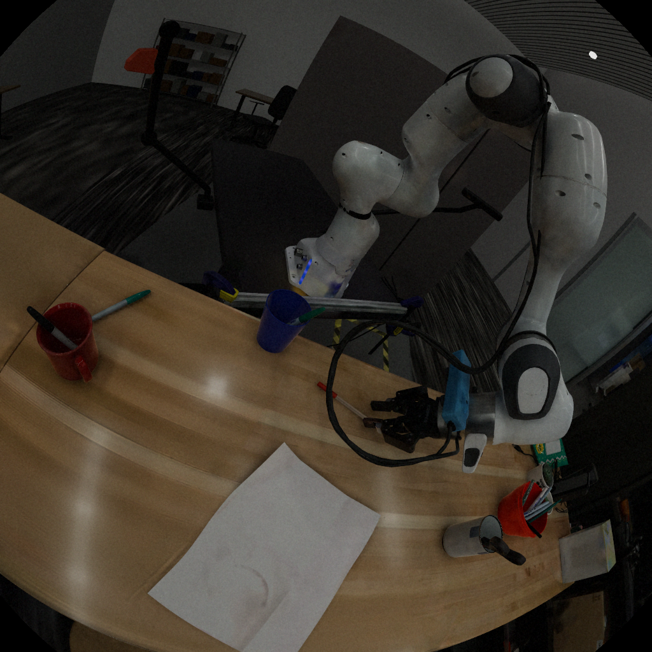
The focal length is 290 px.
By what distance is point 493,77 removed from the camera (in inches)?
8.68

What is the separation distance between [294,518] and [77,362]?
363 mm

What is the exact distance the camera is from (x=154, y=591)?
0.659 ft

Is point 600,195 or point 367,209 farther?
point 367,209

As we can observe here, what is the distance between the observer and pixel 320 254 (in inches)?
26.57

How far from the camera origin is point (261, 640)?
0.685ft

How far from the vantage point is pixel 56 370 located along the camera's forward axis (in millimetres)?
286

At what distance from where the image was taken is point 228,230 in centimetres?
76.0

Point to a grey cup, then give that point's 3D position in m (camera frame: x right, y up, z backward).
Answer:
(457,536), at (0.231, -0.370, -0.382)

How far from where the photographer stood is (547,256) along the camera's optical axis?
320 mm

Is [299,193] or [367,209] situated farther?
[299,193]

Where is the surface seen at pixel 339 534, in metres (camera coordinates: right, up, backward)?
(0.019, -0.310, -0.356)

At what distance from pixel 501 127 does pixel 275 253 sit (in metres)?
0.634

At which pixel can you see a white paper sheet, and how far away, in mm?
(228, 571), 264 mm

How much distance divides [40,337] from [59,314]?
53mm

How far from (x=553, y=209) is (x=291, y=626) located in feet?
2.043

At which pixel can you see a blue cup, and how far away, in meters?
(290,309), 0.529 meters

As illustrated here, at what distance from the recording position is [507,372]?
33.4cm

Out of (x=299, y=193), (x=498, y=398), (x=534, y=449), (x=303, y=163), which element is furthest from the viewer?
(x=303, y=163)

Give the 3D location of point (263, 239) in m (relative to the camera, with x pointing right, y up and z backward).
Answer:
(-0.180, 0.252, -0.806)

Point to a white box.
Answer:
[568,549]
